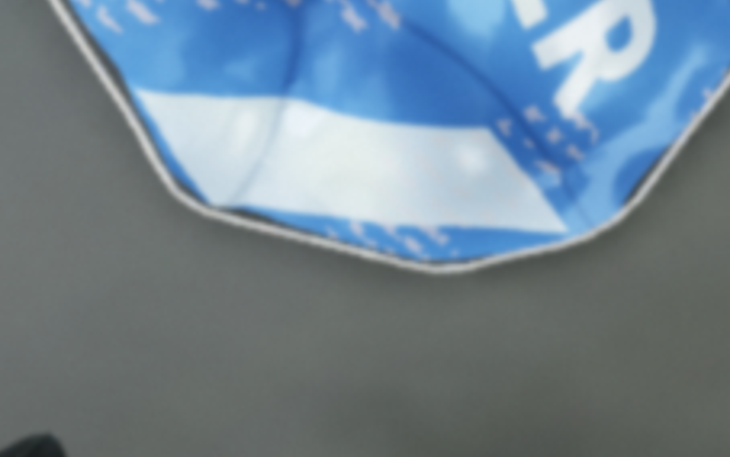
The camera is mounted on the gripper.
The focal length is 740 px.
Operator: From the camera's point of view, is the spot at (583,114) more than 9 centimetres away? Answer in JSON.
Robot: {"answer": true}
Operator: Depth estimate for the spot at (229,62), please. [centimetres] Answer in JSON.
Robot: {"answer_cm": 11.9}
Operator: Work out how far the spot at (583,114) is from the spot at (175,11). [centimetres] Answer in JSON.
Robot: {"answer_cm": 6.1}
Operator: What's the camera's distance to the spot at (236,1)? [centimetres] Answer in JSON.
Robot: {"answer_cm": 11.1}
